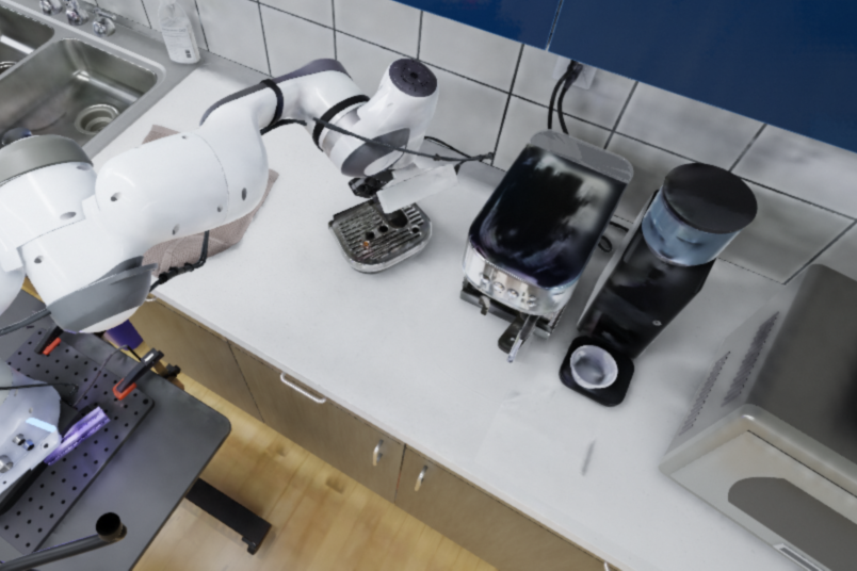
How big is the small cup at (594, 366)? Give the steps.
Physical size ≈ 7.3 cm
Edge pixels: (571, 366), (616, 366)
Size in pixels = 616 − 571 = 45 px
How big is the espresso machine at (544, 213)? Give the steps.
Physical size ≈ 33.7 cm
Edge pixels: (493, 314), (583, 140)
Size in pixels = √((583 − 493)² + (314 − 140)²) = 196 px
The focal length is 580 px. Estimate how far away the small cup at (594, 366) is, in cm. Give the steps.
Distance from the camera = focal length × physical size / size in pixels = 580 × 7.3 / 45 = 94.1 cm
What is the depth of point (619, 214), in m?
1.196
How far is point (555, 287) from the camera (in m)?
0.766
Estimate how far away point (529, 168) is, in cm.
87.7
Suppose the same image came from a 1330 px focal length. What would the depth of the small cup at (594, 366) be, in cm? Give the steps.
Distance from the camera = focal length × physical size / size in pixels = 1330 × 7.3 / 45 = 215.8 cm
